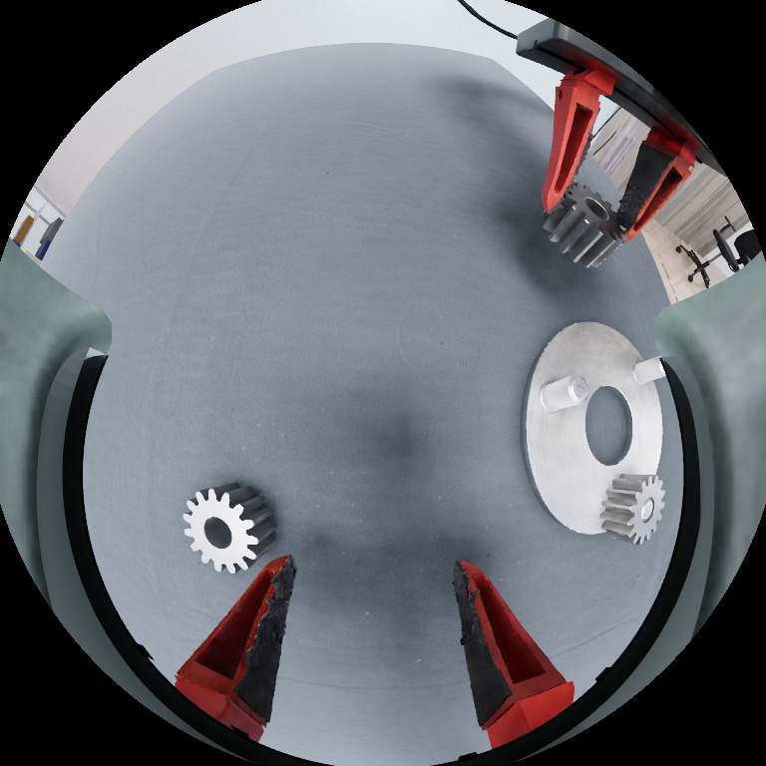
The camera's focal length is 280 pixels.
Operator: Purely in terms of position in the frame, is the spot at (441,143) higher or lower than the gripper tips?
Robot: higher
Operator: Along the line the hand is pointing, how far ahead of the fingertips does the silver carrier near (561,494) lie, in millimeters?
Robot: 35
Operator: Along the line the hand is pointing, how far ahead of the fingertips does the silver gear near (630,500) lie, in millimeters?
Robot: 15
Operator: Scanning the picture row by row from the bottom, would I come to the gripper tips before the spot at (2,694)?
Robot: no
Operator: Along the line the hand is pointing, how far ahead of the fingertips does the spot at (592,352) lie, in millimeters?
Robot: 61
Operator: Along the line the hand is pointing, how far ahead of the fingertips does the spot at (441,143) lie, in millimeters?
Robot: 132
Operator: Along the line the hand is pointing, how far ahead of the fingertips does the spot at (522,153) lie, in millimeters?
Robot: 140
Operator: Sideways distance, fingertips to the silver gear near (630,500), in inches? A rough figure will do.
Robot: right by 6
